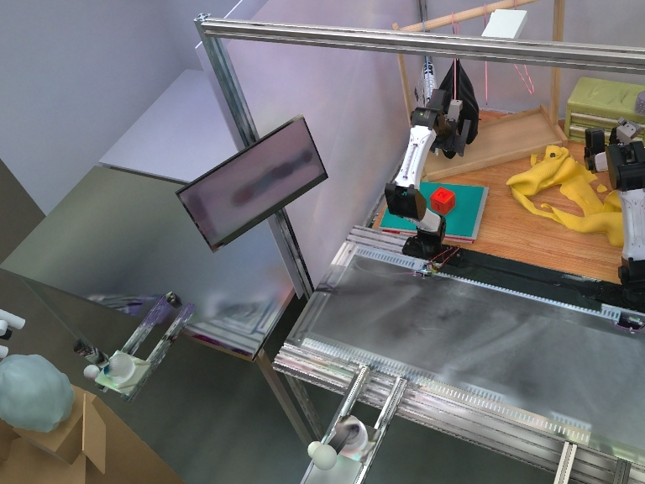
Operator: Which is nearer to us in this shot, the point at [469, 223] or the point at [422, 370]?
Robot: the point at [422, 370]
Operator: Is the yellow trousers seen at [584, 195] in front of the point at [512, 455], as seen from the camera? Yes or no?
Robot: no
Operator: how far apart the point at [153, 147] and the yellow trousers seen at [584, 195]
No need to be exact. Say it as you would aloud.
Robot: six feet
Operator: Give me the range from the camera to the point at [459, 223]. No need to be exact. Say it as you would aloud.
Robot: seven feet
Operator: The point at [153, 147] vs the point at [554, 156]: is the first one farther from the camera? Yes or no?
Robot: yes
